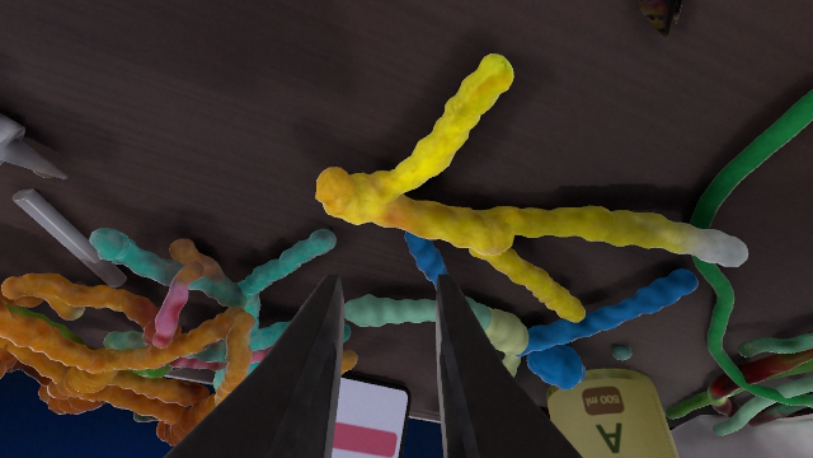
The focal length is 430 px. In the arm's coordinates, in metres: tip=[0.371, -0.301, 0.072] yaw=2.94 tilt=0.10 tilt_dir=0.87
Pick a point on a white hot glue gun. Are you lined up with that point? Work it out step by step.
White hot glue gun: at (27, 157)
Where the gripper would land: (399, 173)
Offset right in the picture ≈ -0.118 m
Offset up in the picture ≈ 0.003 m
Picture right, in the arm's axes = (cos(yaw), sin(yaw)) = (cos(2.94), sin(2.94)) = (-0.980, 0.200)
Picture up, in the arm's axes = (-sin(yaw), cos(yaw)) = (-0.200, -0.980)
Move = offset right × picture right + offset up × picture up = -0.118 × (-0.980, 0.200) + 0.003 × (-0.200, -0.980) = (0.115, -0.027) m
Goal = tip + move = (0.371, -0.301) + (0.115, -0.027) = (0.486, -0.328) m
Length of the move = √(0.115² + (-0.027)²) = 0.118 m
Lined up (within 0.02 m)? 0.118 ≥ 0.02, so no
